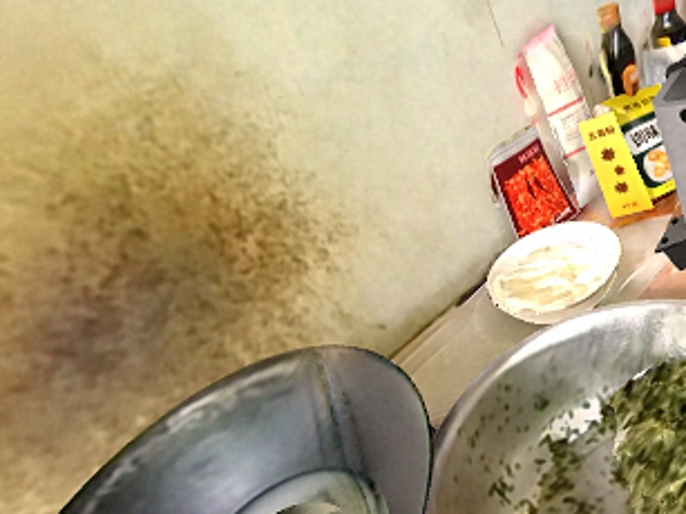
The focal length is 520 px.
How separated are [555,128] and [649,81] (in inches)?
8.55

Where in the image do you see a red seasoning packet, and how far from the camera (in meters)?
(537, 208), 0.740 meters

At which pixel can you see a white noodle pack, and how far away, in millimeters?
[537,52], 700 millimeters

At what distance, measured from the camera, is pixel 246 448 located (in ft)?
1.86

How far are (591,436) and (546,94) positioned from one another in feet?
1.61

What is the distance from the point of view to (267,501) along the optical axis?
0.53 meters

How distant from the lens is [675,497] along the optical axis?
13.07 inches

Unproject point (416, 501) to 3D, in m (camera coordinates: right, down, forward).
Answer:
(0.058, 0.186, 0.386)

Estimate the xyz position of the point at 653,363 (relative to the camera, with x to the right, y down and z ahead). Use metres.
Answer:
(0.300, 0.102, 0.434)

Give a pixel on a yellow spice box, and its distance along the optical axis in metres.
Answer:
[608, 170], 0.674 metres

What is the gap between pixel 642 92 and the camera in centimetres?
71.6

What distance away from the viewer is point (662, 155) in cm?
67.3

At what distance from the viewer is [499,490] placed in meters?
0.43

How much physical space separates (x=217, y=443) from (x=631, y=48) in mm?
727

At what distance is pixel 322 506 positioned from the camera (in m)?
0.48

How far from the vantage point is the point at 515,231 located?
2.444 ft
